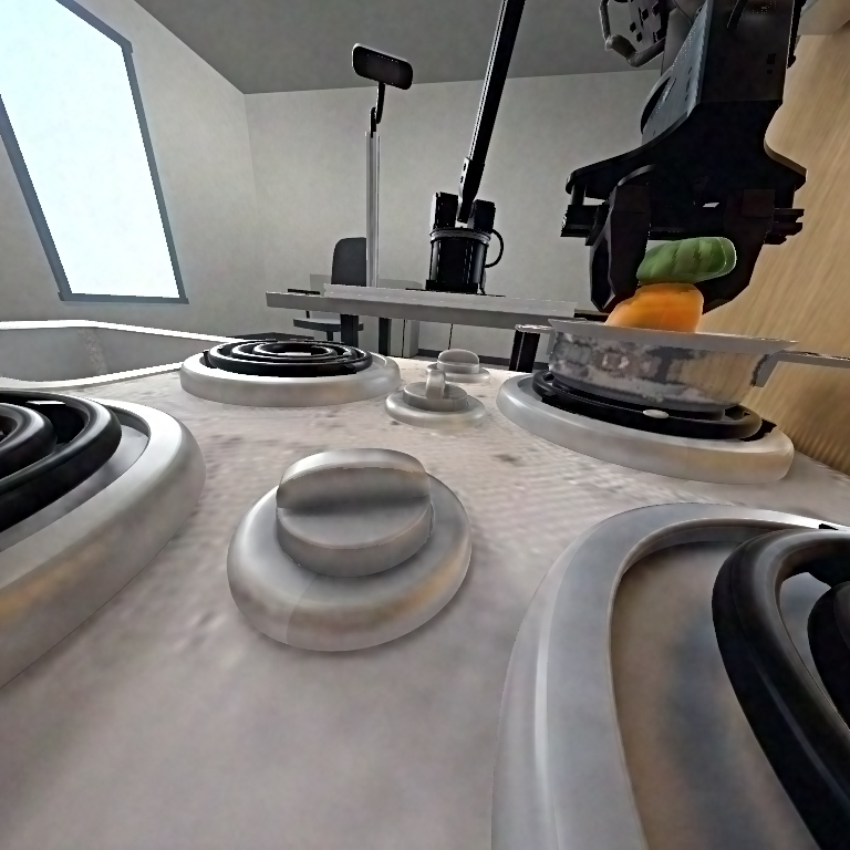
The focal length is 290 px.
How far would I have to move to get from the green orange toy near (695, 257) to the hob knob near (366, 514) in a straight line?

The distance from the green orange toy near (695, 257) to the hob knob near (366, 514) is 16.3 centimetres.

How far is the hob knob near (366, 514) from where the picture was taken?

The hob knob near (366, 514) is at a depth of 6.0 centimetres.

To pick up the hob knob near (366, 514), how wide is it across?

The estimated width of the hob knob near (366, 514) is 3.2 centimetres.

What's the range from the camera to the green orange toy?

The range from the camera to the green orange toy is 11.8 centimetres.

